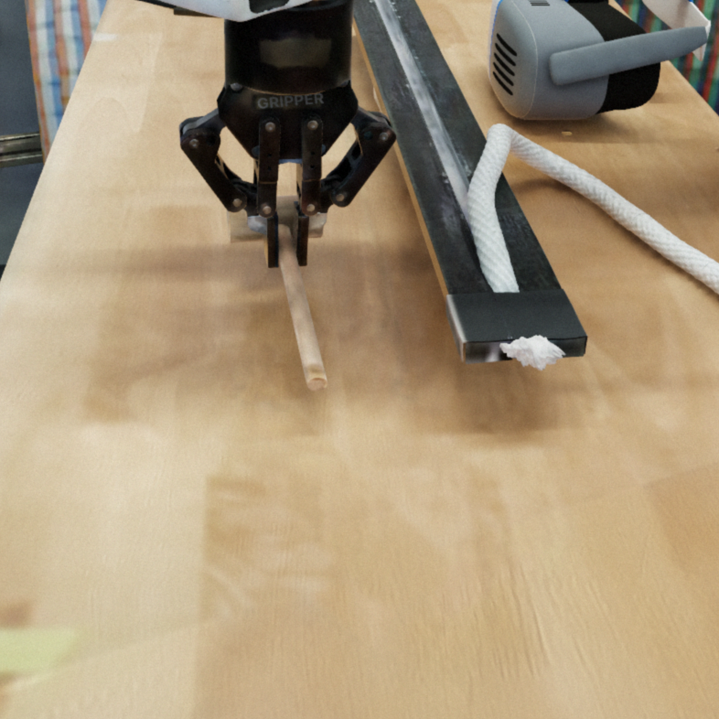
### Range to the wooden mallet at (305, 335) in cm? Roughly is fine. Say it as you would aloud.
Sixty-four centimetres.

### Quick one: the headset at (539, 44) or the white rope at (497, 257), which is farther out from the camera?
The headset.

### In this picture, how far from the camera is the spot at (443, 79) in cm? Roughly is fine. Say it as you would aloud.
Ninety-three centimetres.

